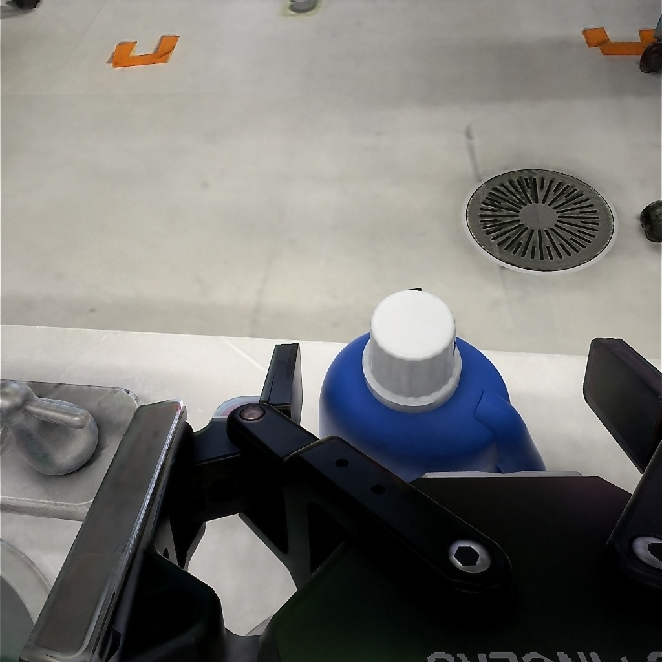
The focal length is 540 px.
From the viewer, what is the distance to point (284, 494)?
0.332 ft

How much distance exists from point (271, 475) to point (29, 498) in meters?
0.169

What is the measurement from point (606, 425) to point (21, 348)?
28.0cm

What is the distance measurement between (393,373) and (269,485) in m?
0.037

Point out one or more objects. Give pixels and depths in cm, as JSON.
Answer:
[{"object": "toy tap knob", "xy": [52, 448], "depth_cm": 21.0}]

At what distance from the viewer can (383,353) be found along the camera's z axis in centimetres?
11.8

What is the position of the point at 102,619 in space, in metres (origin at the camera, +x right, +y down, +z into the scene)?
(-0.029, 0.036, 0.067)

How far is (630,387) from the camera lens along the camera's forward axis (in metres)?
0.135

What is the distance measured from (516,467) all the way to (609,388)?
34mm

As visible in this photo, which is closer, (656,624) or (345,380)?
(656,624)

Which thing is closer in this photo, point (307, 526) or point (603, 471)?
point (307, 526)

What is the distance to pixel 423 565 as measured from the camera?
74 millimetres

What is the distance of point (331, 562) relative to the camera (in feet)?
0.272

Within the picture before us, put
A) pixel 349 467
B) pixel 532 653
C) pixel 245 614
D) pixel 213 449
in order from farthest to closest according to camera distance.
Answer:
pixel 245 614, pixel 213 449, pixel 349 467, pixel 532 653

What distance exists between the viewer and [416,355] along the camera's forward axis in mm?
115

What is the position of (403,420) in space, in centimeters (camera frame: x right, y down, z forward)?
(1.8, 2.2, 13.3)

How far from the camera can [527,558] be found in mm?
81

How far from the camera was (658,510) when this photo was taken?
81mm
